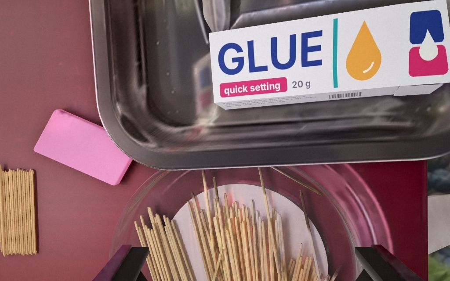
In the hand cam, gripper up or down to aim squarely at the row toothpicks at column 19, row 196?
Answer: Up
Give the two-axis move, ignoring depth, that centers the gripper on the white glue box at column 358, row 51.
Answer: Right 5.4 centimeters, then up 9.8 centimeters
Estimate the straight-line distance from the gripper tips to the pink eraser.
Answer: 12.0 centimeters
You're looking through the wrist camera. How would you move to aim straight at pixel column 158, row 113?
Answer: Left 5.2 centimeters, then up 6.5 centimeters
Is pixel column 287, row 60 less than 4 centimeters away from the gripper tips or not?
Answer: No
